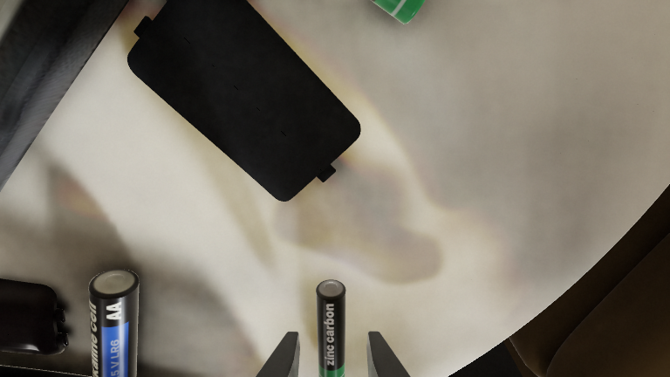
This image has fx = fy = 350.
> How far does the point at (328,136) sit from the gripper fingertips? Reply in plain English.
It measures 7.1 cm.
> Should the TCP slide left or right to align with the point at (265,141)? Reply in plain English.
Confirmed: left.
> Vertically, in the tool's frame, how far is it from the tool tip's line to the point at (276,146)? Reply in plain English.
Moving 6.7 cm up aligns it.
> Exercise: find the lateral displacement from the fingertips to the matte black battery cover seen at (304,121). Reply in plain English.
From here, 0.8 cm left.
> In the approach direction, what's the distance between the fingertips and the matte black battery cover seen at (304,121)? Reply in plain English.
1.3 cm or so.
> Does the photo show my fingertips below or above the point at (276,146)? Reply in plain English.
The fingertips appear below the point at (276,146) in the photo.
